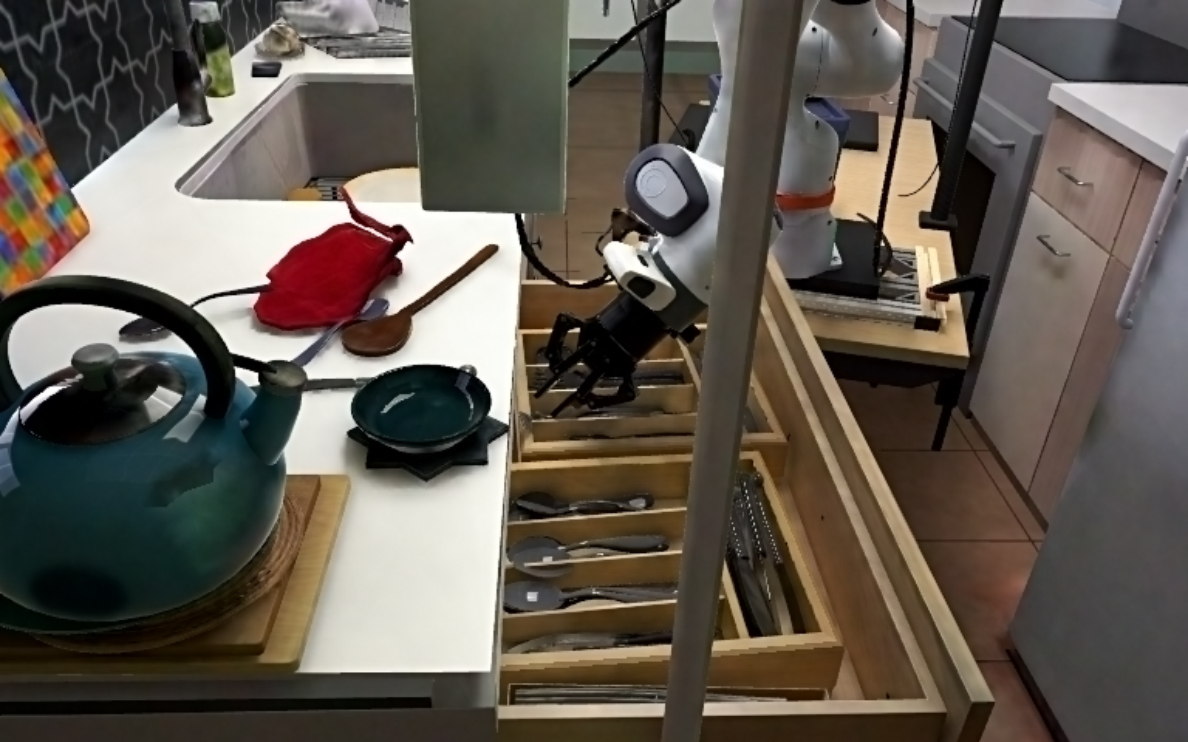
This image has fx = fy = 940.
Which of the wooden utensil at pixel (x=390, y=328) and the wooden board at pixel (x=334, y=501) is at the front, depth-wise?
a) the wooden board b) the wooden utensil
a) the wooden board
Find the real distance, not the image one, between the dark green dish at pixel (x=438, y=422) and the kettle at pixel (x=152, y=388).
a) 500 millimetres b) 287 millimetres
b) 287 millimetres
The dark green dish at pixel (x=438, y=422) and the small wooden board at pixel (x=254, y=640): which of them is farther from the lens?
a) the small wooden board b) the dark green dish
b) the dark green dish
Grasp planning: width of the kettle at pixel (x=152, y=388)?
a) 61 millimetres b) 99 millimetres
b) 99 millimetres
Say which is nearer to the lens: the red towel at pixel (x=344, y=277) or the kettle at pixel (x=152, y=388).
a) the kettle b) the red towel
a) the kettle
